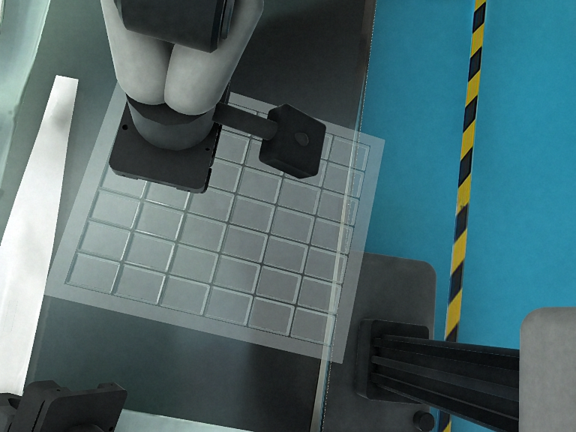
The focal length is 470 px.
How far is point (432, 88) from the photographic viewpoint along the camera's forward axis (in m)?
1.440

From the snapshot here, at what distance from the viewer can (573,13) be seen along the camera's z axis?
63.53 inches

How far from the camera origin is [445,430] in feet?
4.065

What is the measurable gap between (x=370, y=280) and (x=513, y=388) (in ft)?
1.783

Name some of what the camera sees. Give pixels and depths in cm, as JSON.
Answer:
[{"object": "long white strip", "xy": [22, 261], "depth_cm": 41.2}]

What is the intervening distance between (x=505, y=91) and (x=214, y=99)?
57.17 inches

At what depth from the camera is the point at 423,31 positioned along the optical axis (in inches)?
58.08

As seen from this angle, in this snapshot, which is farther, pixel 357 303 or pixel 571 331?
pixel 357 303

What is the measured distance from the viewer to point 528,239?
1.404 meters

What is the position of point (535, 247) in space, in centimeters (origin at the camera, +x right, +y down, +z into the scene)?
(73.2, 9.4, 140.3)

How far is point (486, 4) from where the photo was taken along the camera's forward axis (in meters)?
1.546

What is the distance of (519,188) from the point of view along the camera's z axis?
4.699 feet

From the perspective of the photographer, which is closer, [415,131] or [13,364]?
[13,364]

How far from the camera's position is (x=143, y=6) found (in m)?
0.226

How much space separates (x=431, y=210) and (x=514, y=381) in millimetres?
838

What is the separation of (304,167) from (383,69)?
118.9 centimetres

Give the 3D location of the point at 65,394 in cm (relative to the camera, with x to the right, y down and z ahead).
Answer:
(-14.9, 12.0, 31.8)
